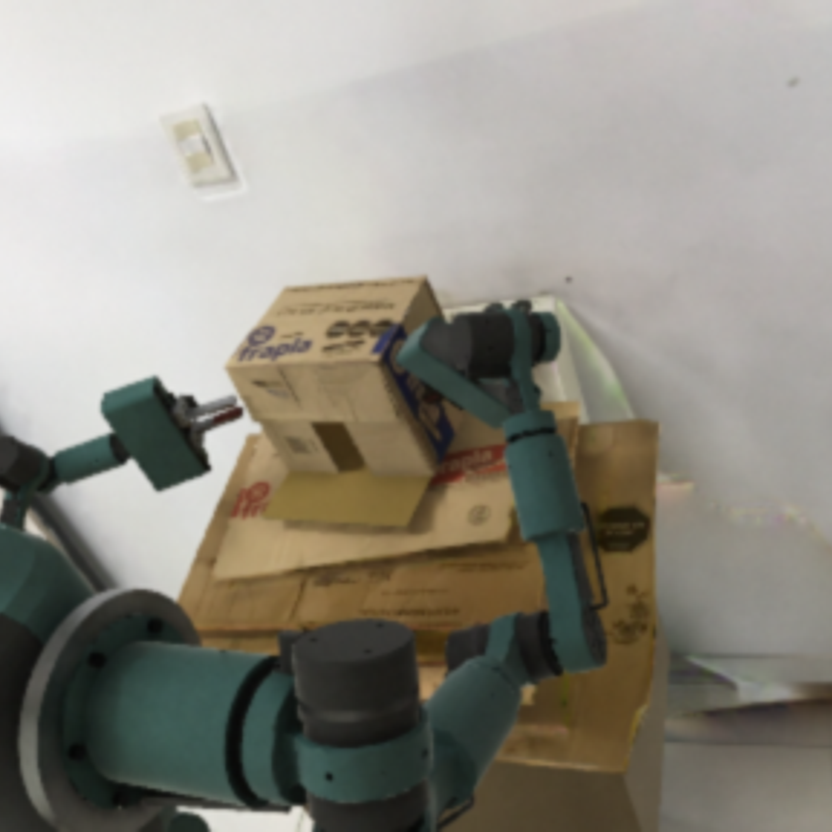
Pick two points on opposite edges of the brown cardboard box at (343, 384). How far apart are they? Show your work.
Actual span ≈ 33.5 cm
Endpoints: (322, 283), (373, 525)
Apparent span = √((373 − 322)² + (525 − 283)²) = 247 px
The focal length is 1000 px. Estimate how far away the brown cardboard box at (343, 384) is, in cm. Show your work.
Distance from the camera = focal length × actual span ÷ apparent span = 1000 × 33.5 ÷ 247 = 135.6 cm
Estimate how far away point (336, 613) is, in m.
1.211
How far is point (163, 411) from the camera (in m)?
1.268
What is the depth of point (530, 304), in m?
1.438
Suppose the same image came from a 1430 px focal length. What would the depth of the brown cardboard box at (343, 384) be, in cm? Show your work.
Distance from the camera = focal length × actual span ÷ apparent span = 1430 × 33.5 ÷ 247 = 193.9 cm
